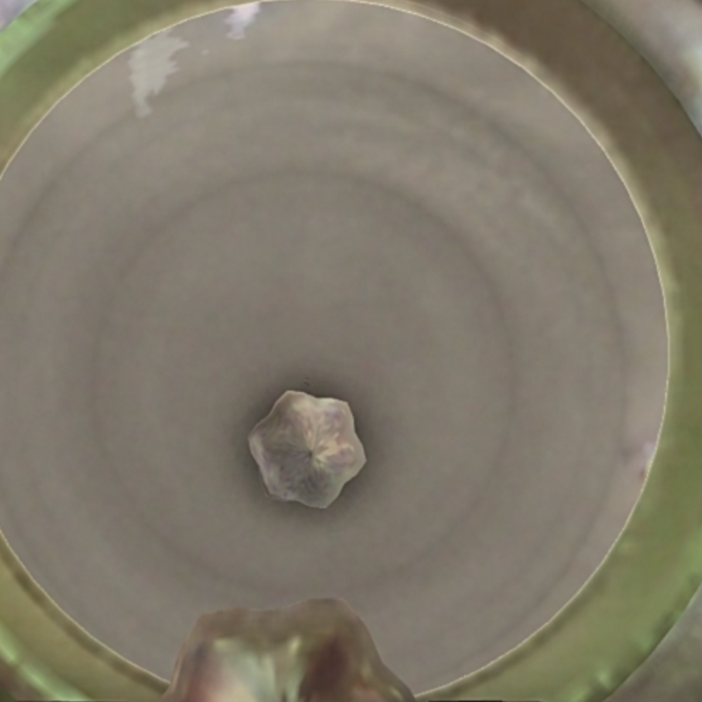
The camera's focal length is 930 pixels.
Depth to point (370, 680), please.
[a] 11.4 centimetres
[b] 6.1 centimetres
a
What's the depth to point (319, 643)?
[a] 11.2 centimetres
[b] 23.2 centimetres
a
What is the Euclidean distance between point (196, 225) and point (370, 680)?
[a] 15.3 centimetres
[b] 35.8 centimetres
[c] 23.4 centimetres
c
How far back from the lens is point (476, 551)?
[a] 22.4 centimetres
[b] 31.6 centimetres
b
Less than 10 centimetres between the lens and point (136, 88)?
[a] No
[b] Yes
a
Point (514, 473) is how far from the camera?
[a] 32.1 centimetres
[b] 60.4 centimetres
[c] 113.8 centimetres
a
